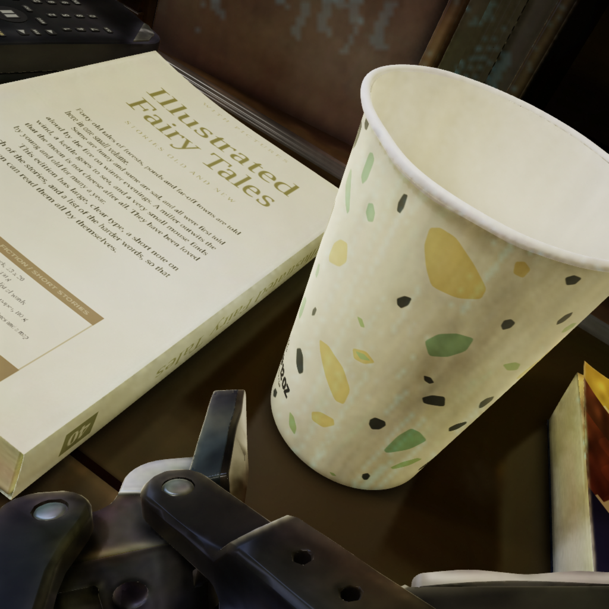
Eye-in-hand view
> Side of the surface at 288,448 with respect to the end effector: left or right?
left
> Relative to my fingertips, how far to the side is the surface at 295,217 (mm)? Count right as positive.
-33
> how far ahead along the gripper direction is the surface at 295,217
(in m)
0.137
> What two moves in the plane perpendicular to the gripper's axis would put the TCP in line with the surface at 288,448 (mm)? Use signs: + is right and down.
-35, 38
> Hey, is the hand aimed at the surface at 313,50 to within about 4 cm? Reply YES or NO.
NO
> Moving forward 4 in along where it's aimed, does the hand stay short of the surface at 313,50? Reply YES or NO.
YES
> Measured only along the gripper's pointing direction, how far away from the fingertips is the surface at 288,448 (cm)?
5.1
